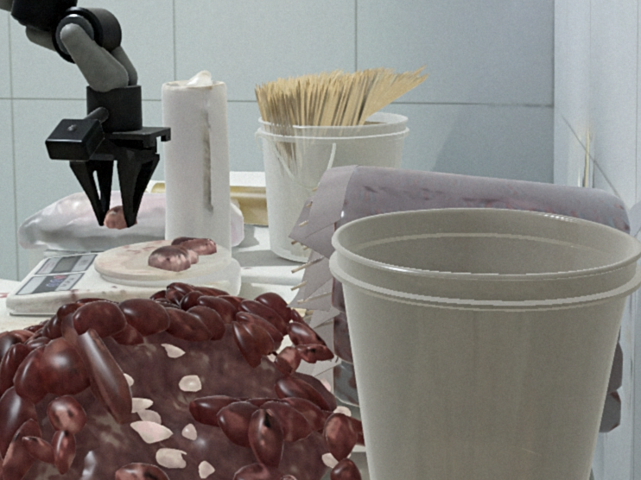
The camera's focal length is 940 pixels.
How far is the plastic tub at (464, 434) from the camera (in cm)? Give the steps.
True size ≈ 14.3 cm
Edge pixels: (355, 374), (609, 374)
Size in the image = 609 − 355 = 254 px
Depth = focal length × true size ÷ size in the image = 940 × 14.3 ÷ 254 = 52.9 cm
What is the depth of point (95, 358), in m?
0.587
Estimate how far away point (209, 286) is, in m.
0.949
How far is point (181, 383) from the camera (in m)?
0.656
